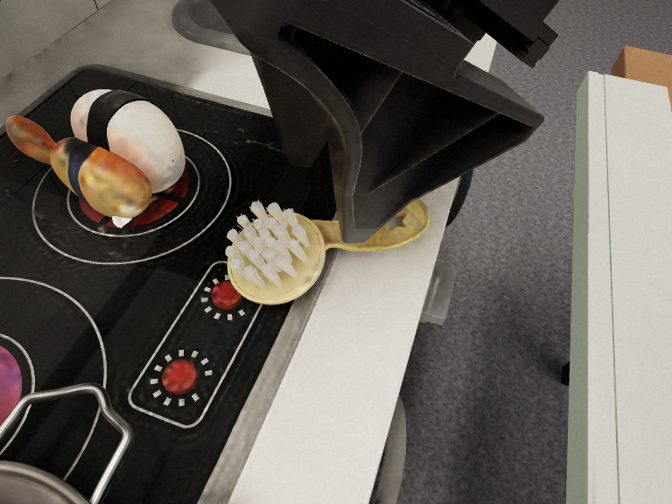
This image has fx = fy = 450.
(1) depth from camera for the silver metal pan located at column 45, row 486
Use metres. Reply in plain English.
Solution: Somewhere near 0.115 meters.
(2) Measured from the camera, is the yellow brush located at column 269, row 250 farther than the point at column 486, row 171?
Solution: no
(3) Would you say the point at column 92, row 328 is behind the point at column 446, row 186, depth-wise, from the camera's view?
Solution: no
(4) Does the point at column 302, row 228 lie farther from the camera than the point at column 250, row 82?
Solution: no
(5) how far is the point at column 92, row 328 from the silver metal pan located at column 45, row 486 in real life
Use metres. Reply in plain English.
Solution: 0.069 meters or so.
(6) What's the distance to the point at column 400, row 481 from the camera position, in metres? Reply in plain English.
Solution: It's about 0.282 meters away.
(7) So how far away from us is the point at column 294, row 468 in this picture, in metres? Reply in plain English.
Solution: I'd say 0.151 meters.
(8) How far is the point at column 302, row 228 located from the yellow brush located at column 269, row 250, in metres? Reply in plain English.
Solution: About 0.014 meters, straight-line.
